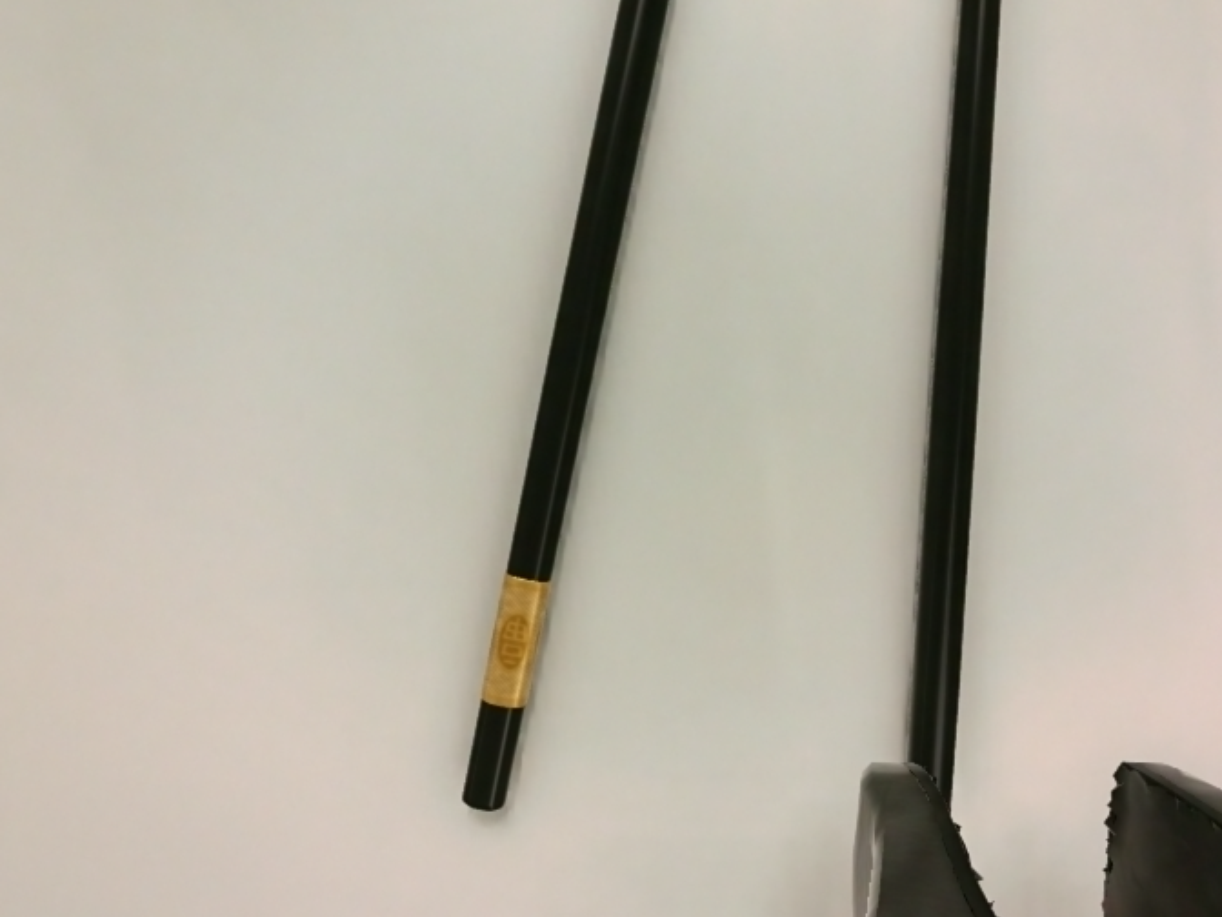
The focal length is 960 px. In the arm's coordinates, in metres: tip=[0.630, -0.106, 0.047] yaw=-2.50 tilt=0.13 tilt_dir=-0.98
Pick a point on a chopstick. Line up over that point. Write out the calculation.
Chopstick: at (966, 148)
Where the gripper would land: (940, 714)
Error right in the image ≈ -0.001 m
Error up in the image ≈ 0.083 m
Image right, in the arm's axes = (cos(yaw), sin(yaw)) = (cos(-2.50), sin(-2.50)) = (-0.801, -0.598)
Image up, in the arm's axes = (-sin(yaw), cos(yaw)) = (0.598, -0.801)
Move = error right × image right + error up × image up = -0.001 × (-0.801, -0.598) + 0.083 × (0.598, -0.801) = (0.050, -0.066) m
Goal = tip + move = (0.630, -0.106) + (0.050, -0.066) = (0.680, -0.172) m
Distance to move = √(0.050² + (-0.066)²) = 0.083 m
Lined up before the move (within 0.02 m)? 0.083 ≥ 0.02, so no
